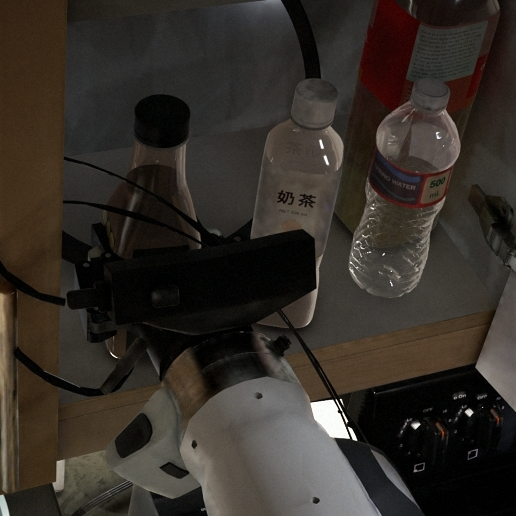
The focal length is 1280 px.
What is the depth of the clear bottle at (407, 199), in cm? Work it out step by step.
Real size ≈ 6.2 cm
Endpoints: (365, 187), (440, 209)
Apparent size = √((440 − 365)² + (209 − 187)²) = 78 px
Distance from the camera = focal length × real size / apparent size = 1280 × 6.2 / 78 = 101.7 cm
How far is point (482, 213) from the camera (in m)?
1.056
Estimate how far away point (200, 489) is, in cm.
134.2
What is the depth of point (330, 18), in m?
1.159
